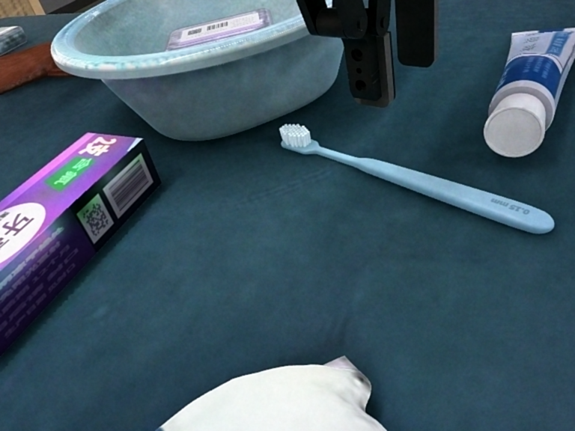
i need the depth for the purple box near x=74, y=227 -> approximately 28.0 centimetres
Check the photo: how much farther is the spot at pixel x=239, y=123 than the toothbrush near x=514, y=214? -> approximately 12.2 centimetres
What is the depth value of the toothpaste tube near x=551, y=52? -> approximately 32.4 centimetres
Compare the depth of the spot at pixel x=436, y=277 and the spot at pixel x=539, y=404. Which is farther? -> the spot at pixel x=436, y=277
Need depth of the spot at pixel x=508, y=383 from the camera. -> approximately 18.7 centimetres
